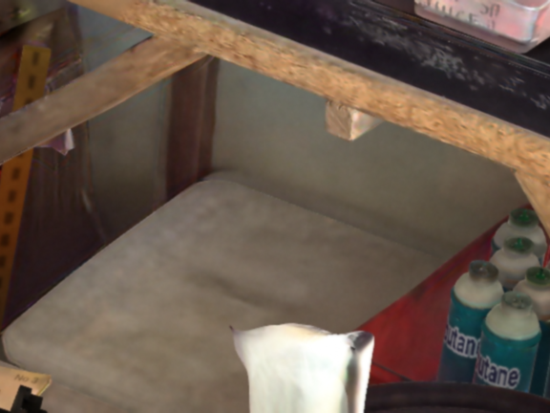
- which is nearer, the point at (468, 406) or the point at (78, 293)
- It looks like the point at (468, 406) is nearer.
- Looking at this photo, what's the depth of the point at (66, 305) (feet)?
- It's 10.4 ft away.
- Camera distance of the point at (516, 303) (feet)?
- Roughly 9.5 ft from the viewpoint.
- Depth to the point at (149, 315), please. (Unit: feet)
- 10.4 ft from the camera.
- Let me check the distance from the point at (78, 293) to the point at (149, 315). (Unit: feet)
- They're about 0.3 ft apart.
